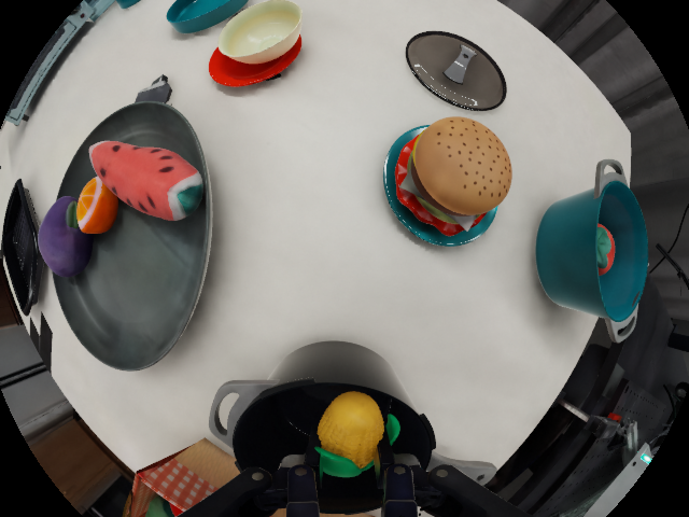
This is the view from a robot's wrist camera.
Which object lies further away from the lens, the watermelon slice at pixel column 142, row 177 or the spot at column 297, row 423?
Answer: the spot at column 297, row 423
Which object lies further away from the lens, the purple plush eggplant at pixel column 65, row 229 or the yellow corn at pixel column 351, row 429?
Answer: the purple plush eggplant
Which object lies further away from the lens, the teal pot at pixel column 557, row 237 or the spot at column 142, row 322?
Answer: the spot at column 142, row 322
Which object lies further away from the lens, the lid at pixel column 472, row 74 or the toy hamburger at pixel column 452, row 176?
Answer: the lid
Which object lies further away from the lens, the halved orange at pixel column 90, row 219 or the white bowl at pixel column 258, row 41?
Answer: the white bowl
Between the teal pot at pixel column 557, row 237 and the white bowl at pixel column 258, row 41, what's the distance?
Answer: 329 mm
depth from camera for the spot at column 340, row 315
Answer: 188 mm
